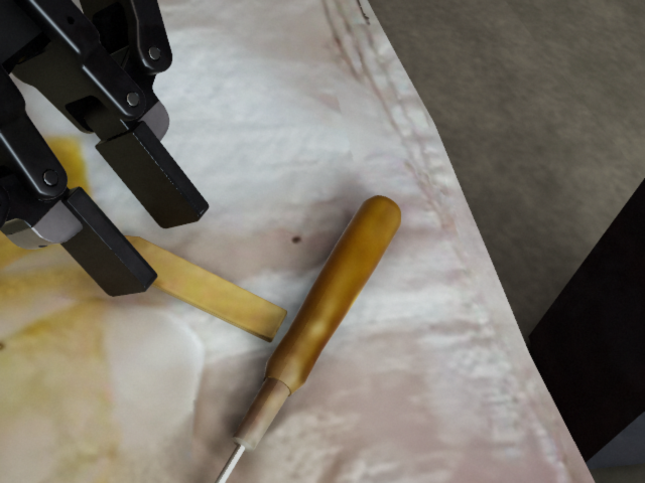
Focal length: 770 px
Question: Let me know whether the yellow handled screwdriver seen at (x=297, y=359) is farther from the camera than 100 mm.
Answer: yep

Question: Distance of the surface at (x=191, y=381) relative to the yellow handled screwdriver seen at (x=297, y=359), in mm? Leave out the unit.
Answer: 35

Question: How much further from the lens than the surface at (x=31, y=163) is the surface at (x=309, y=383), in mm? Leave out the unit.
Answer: 41

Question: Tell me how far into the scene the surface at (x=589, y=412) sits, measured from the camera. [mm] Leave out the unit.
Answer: 628

